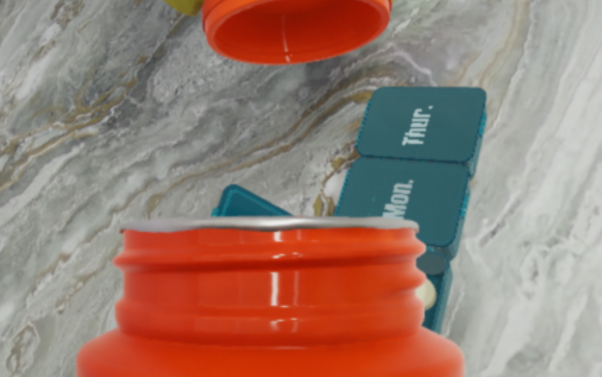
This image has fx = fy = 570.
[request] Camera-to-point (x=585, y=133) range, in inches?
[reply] 7.8 inches
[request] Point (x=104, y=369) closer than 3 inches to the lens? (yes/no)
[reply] yes
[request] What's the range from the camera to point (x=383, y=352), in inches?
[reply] 2.4 inches
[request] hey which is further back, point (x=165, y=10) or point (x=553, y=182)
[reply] point (x=165, y=10)
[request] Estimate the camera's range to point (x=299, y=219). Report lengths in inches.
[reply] 2.4 inches
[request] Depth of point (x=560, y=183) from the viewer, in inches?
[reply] 7.6 inches
